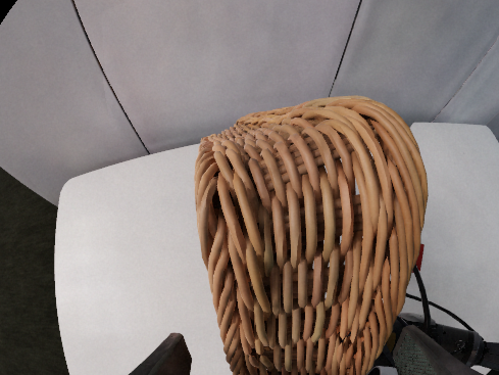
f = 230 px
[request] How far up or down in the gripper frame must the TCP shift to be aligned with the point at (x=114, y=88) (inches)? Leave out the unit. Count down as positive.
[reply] -7.5
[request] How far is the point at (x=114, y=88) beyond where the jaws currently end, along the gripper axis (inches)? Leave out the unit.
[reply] 9.6
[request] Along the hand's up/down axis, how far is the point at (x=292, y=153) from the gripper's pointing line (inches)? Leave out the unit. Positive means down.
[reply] -3.2
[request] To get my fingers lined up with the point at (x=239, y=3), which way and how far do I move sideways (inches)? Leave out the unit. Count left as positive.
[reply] +2.4
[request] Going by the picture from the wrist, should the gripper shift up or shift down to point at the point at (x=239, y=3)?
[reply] up
